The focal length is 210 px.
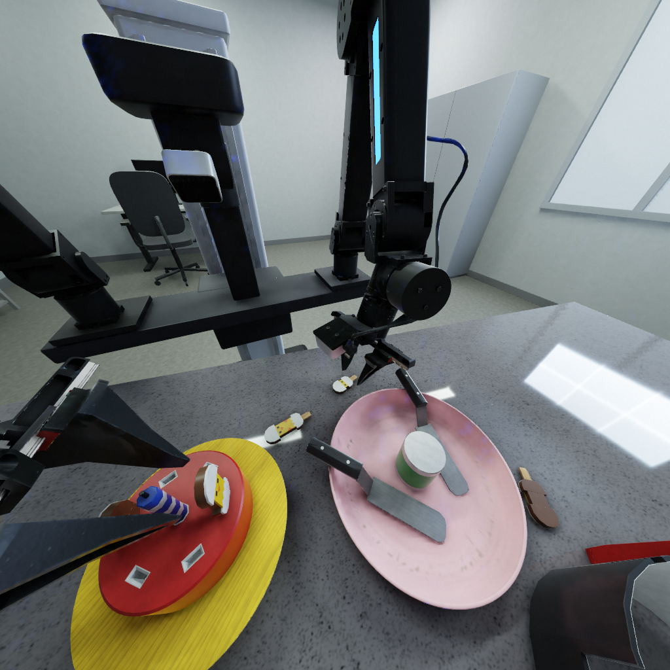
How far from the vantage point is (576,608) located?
0.16 m

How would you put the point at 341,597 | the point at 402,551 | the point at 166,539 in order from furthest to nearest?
1. the point at 402,551
2. the point at 341,597
3. the point at 166,539

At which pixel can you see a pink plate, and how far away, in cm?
(498,541), 22.0 cm

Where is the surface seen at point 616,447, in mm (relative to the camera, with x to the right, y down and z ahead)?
(428, 171, 312)

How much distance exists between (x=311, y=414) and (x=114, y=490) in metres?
0.27

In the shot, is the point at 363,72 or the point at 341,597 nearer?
the point at 341,597

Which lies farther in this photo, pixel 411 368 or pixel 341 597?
pixel 411 368

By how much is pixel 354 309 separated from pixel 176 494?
6.728ft

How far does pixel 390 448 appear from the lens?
0.30 meters

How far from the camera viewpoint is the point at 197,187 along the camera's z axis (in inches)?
8.32

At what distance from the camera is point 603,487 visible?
0.27 meters

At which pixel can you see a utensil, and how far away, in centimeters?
(373, 488), 25.8 centimeters

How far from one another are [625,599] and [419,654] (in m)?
0.16

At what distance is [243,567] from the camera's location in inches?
7.00

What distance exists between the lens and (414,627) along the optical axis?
0.611 ft

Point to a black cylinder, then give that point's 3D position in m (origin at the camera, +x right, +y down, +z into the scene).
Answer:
(566, 627), at (0.175, 0.221, 0.155)

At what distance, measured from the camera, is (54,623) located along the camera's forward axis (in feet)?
0.61

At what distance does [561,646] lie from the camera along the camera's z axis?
0.506 ft

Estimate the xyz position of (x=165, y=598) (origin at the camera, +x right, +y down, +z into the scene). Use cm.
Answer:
(-11.7, 18.1, 14.1)

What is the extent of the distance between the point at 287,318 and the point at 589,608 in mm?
649
